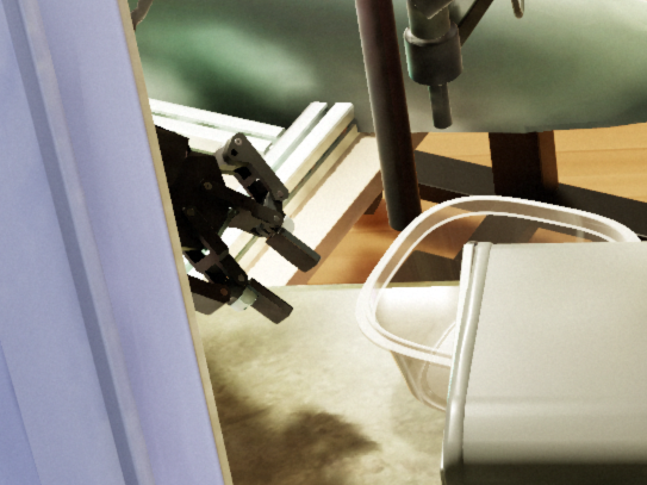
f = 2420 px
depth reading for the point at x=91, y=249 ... 1089 millimetres
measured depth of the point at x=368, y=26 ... 2093 millimetres
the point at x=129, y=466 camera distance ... 1158 millimetres
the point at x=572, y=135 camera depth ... 3584 millimetres
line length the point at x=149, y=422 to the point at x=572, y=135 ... 2471 millimetres
